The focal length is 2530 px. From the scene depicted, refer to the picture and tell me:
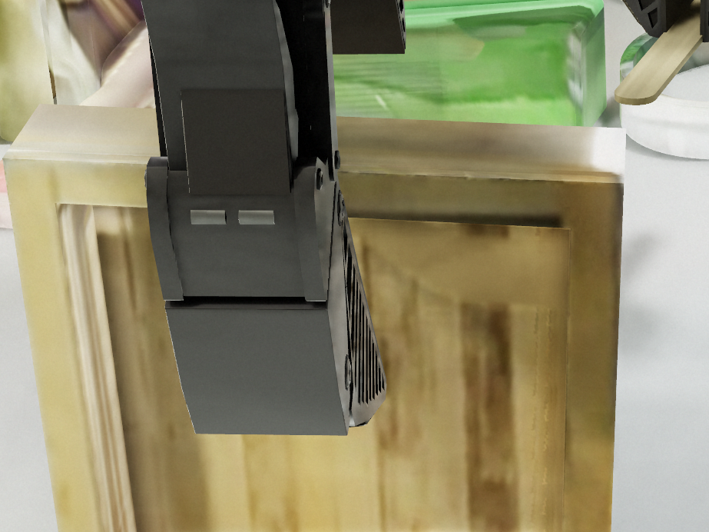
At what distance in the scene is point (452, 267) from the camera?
19.43 inches

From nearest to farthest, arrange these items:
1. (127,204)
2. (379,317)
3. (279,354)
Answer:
1. (279,354)
2. (127,204)
3. (379,317)

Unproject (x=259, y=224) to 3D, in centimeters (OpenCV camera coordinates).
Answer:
(-1.4, -0.6, 36.2)

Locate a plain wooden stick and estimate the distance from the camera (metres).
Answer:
(680, 49), 0.591 metres

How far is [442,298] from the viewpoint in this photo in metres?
0.497

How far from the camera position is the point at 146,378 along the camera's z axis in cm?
51.1

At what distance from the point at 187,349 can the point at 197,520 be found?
5.78 inches

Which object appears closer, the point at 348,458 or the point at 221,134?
the point at 221,134

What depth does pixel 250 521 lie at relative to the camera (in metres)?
0.523

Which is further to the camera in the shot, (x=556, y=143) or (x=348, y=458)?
(x=348, y=458)

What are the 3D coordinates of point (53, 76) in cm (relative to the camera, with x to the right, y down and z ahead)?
(-9.6, -6.1, 80.8)

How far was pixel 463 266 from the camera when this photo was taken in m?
0.493

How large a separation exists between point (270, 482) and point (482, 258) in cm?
6.8

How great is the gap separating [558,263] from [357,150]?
0.049 m

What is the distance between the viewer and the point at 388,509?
0.519 m

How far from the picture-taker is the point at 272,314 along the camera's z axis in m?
0.375

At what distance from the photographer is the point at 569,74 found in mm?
738

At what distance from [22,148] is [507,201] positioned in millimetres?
91
